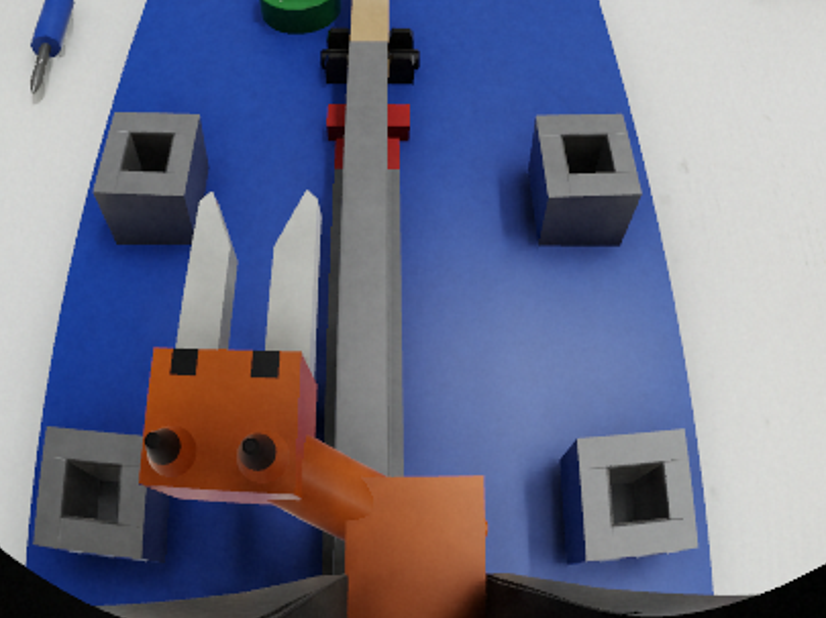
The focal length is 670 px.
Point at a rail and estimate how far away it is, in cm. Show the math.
Pixel: (366, 149)
Endpoints: (330, 259), (401, 259)
Size in the image = 401 - 330 = 71 px
Physical size ≈ 2.0 cm
Distance from the camera = focal length · physical size / size in the image = 670 · 2.0 / 71 = 18.9 cm
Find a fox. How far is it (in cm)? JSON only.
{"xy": [198, 437], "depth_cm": 8.7}
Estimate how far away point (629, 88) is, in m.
0.247
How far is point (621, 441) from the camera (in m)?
0.143
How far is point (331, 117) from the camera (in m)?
0.208
